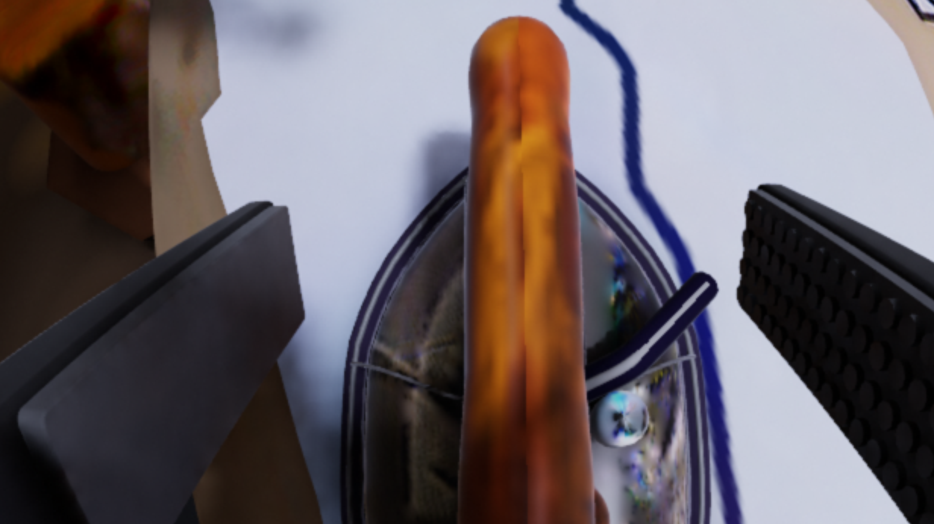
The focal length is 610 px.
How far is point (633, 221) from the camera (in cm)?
26.9
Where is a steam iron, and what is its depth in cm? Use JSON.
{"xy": [505, 364], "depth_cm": 13.3}
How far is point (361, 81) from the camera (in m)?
0.297
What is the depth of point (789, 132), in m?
0.284
